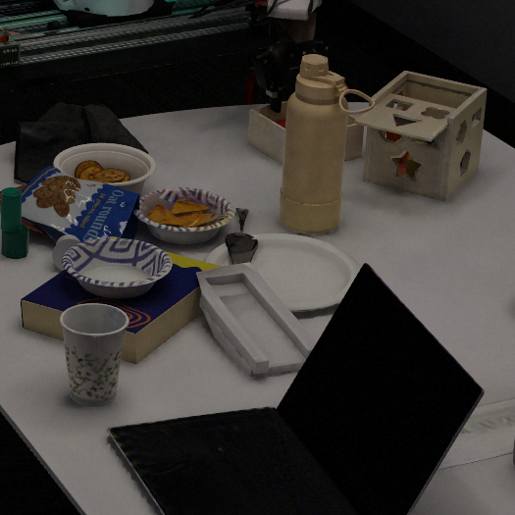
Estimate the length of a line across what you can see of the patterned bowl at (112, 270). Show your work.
True span: about 14.5 cm
Opposite edges: (64, 268), (170, 268)
Span in pixels = 170 - 64 = 106 px
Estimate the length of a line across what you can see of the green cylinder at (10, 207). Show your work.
True span: about 6.5 cm
Opposite edges: (10, 187), (10, 232)
Span in pixels = 232 - 187 = 45 px
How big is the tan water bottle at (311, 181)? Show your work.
True span: about 20.8 cm
Opposite edges: (308, 233), (318, 100)
Span in pixels = sqrt((318 - 308)^2 + (233 - 100)^2) = 133 px
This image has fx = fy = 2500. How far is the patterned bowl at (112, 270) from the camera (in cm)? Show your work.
Distance from the camera = focal length * true span / span in pixels = 2500 * 14.5 / 106 = 342.0 cm
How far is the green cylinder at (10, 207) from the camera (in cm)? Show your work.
Distance from the camera = focal length * true span / span in pixels = 2500 * 6.5 / 45 = 361.1 cm
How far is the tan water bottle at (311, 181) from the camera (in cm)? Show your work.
Distance from the camera = focal length * true span / span in pixels = 2500 * 20.8 / 133 = 391.0 cm
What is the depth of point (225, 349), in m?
3.396
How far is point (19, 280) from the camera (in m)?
3.558
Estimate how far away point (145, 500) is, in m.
3.044
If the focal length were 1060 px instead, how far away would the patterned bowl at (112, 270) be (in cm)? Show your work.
Distance from the camera = focal length * true span / span in pixels = 1060 * 14.5 / 106 = 145.0 cm
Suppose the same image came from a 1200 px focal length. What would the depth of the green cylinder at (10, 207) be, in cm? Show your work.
Distance from the camera = focal length * true span / span in pixels = 1200 * 6.5 / 45 = 173.3 cm
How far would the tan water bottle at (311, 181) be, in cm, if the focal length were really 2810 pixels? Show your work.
Distance from the camera = focal length * true span / span in pixels = 2810 * 20.8 / 133 = 439.5 cm
